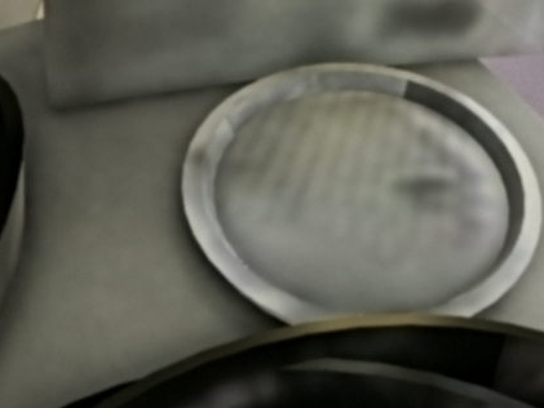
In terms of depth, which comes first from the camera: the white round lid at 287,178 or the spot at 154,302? It's the spot at 154,302.
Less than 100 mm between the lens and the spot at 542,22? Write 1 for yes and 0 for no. 0
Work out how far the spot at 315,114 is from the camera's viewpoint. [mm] Maybe 173 mm.
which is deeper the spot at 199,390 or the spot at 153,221 Looks like the spot at 153,221.
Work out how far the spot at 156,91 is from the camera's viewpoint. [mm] It's roughly 186 mm from the lens.
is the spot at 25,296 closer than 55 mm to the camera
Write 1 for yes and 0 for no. 0
